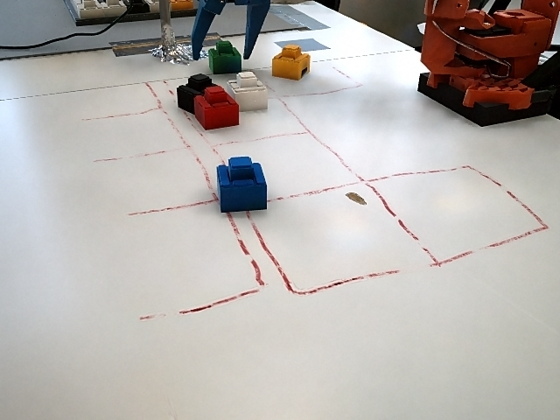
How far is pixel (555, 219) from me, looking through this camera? It's roughly 40.0 cm from the lens.
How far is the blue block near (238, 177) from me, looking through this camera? It's roughly 39.6 cm from the lens.
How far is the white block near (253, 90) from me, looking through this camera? It's roughly 54.4 cm from the lens.
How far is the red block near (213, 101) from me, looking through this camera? It's roughly 51.2 cm from the lens.
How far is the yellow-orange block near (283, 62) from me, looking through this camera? It's roughly 62.5 cm from the lens.
